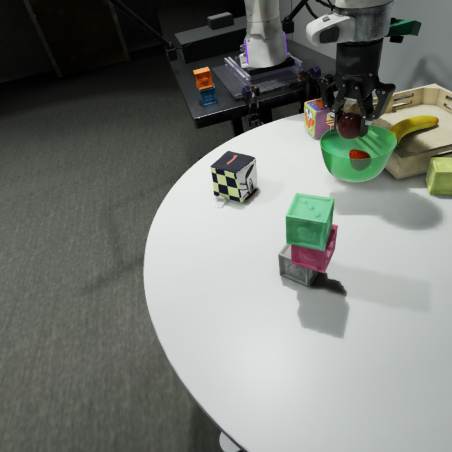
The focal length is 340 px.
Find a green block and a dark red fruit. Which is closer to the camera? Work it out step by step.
Green block: at (308, 228), depth ≈ 44.6 cm
Dark red fruit: at (351, 131), depth ≈ 65.4 cm
Compare the depths: 44.6 < 65.4
Closer to the camera: green block
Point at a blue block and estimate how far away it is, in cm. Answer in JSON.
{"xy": [206, 99], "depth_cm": 116.0}
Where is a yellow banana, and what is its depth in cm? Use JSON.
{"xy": [402, 127], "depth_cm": 80.3}
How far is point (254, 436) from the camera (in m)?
0.402
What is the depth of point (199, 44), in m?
1.646
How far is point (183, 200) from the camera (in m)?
0.785
